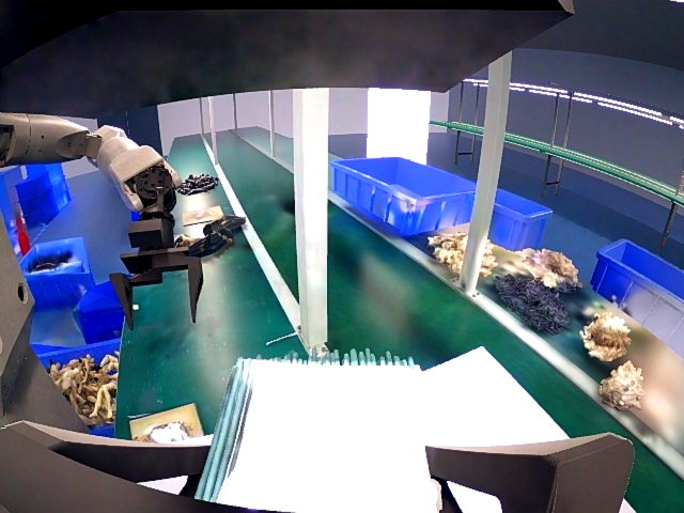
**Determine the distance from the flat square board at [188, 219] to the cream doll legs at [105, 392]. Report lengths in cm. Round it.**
75 centimeters

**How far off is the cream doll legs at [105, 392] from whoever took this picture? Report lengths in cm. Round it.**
77 centimeters

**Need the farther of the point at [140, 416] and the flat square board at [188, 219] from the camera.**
The flat square board at [188, 219]

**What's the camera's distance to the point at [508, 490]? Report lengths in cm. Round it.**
5 centimeters

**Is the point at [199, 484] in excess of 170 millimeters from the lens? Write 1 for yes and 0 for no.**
0

